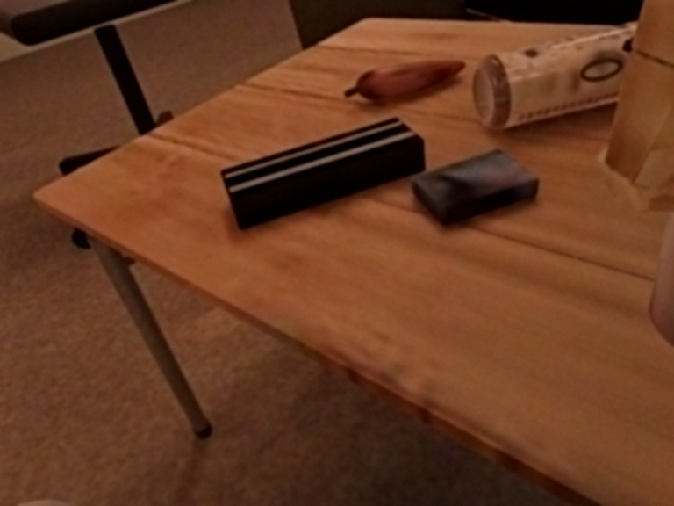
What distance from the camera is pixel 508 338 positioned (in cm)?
27.1

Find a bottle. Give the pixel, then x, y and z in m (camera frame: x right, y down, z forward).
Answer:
(540, 84), at (0.171, -0.141, 0.414)

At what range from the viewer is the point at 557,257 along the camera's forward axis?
31.4 cm

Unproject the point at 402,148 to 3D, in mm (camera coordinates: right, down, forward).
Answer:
(53, -86, 401)

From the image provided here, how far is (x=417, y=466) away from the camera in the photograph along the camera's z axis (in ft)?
2.252

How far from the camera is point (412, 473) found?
2.227 feet

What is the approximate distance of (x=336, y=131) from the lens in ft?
1.678

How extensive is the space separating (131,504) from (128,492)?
2.1cm

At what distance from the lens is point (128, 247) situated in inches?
15.90

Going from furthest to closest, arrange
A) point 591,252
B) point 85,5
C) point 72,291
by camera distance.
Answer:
1. point 72,291
2. point 85,5
3. point 591,252

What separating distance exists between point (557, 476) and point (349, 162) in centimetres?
26.2

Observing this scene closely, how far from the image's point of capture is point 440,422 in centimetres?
24.3

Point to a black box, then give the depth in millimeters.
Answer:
(352, 154), 403 millimeters

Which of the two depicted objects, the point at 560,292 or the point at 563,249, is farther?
the point at 563,249

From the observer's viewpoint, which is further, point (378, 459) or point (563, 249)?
point (378, 459)

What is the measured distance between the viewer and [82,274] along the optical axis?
46.41 inches

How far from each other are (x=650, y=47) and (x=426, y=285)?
0.196 m

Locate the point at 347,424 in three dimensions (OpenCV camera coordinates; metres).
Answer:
(0.015, 0.263, 0.754)

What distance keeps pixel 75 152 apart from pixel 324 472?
1.578 metres
